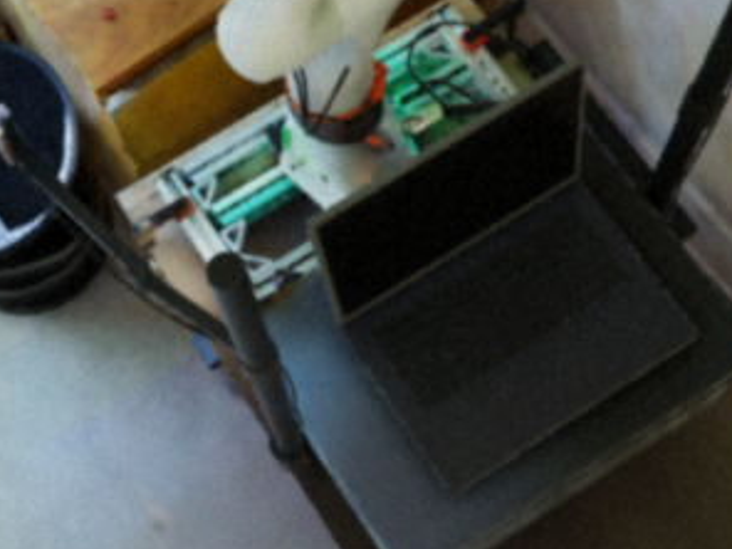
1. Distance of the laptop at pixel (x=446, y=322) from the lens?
roughly 1.47 meters
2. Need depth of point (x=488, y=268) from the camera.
roughly 1.49 meters
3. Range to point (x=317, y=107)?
roughly 1.57 meters
